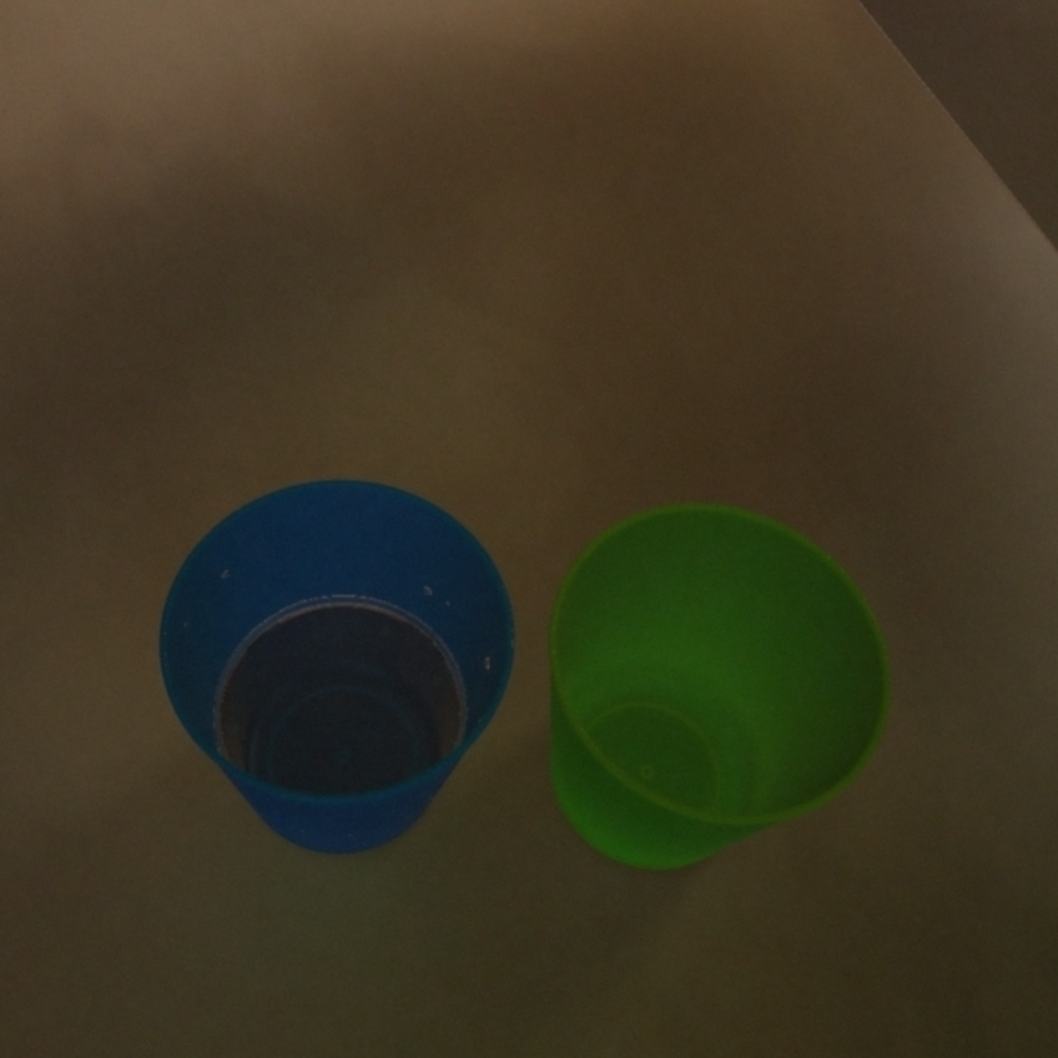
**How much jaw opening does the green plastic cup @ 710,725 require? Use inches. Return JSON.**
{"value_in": 3.1}

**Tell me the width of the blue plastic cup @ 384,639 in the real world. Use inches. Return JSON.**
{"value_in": 3.0}

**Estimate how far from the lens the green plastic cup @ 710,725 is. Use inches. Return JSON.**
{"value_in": 13.6}

